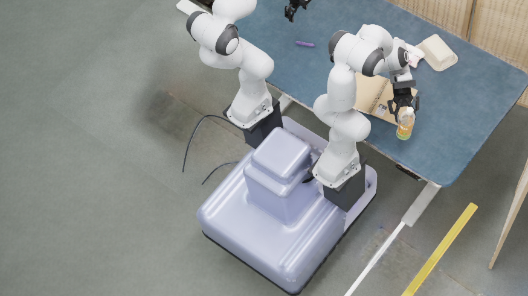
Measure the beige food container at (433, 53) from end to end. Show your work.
Physical size ≈ 17.0 cm
Edges: (424, 39), (448, 66)
Apparent size = √((448 − 424)² + (66 − 39)²) = 36 px
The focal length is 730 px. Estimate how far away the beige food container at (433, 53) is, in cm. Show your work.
Depth = focal length × physical size ÷ apparent size = 730 × 17.0 ÷ 36 = 344.7 cm
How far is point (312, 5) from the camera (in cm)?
360.5
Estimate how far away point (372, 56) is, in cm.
257.2
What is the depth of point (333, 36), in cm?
263.0
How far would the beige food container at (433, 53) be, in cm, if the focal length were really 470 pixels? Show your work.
Depth = focal length × physical size ÷ apparent size = 470 × 17.0 ÷ 36 = 221.9 cm
